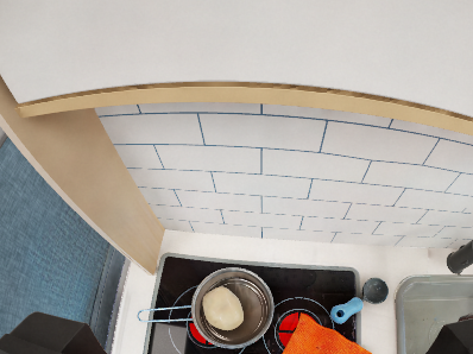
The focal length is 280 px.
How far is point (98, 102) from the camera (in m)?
0.11
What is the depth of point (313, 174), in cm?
25.8
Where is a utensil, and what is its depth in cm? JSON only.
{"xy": [379, 288], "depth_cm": 35.2}
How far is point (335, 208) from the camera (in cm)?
30.9
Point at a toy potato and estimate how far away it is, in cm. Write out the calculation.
Pixel: (225, 308)
Endpoints: (215, 288), (229, 330)
Apparent size = √((229 − 215)² + (330 − 288)²) = 44 px
Actual size ≈ 5.2 cm
Depth = focal length × actual size ÷ apparent size = 280 × 5.2 ÷ 44 = 33.1 cm
